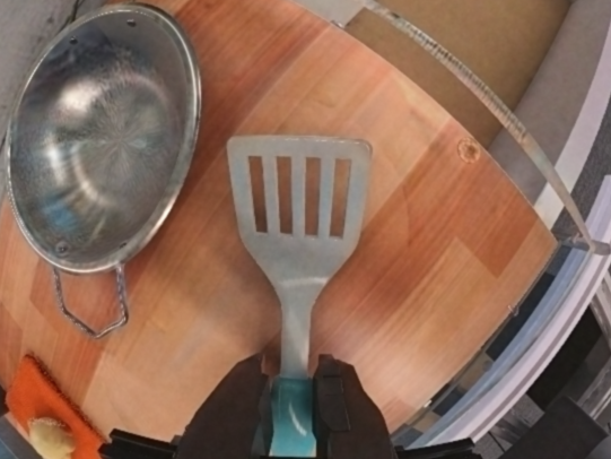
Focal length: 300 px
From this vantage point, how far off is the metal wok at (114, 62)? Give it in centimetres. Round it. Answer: around 9 centimeters
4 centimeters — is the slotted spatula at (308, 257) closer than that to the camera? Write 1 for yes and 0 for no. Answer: 0
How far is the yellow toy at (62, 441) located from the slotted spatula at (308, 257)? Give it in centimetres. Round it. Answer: around 20 centimeters
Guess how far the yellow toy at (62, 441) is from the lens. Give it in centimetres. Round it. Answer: around 10 centimeters
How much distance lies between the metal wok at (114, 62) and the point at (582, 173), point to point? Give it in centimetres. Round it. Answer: around 102 centimeters
